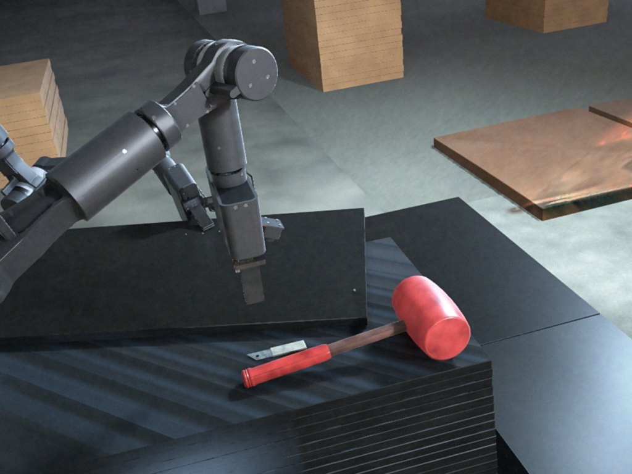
Please report the distance between the lens and the spot at x=506, y=320. [millimeters]
Answer: Around 1496 mm.
Please report the distance between the lens and the red rubber mallet at x=426, y=320. [millimeters]
Answer: Around 887 mm.
Please report the distance between the lens and the utility knife blade at x=274, y=351. [millimeters]
Answer: Around 965 mm.
